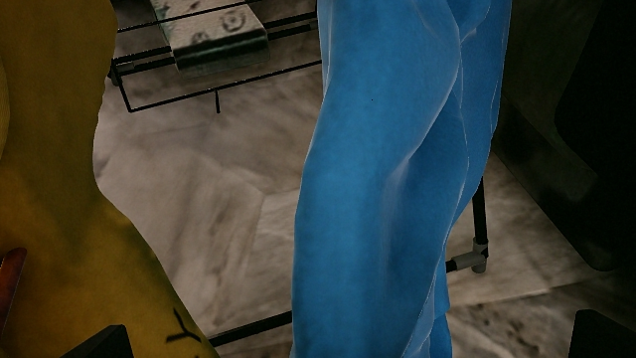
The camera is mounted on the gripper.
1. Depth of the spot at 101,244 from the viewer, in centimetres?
27.4 centimetres
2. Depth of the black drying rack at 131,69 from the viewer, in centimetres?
142.8 centimetres
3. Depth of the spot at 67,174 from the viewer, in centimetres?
26.0 centimetres
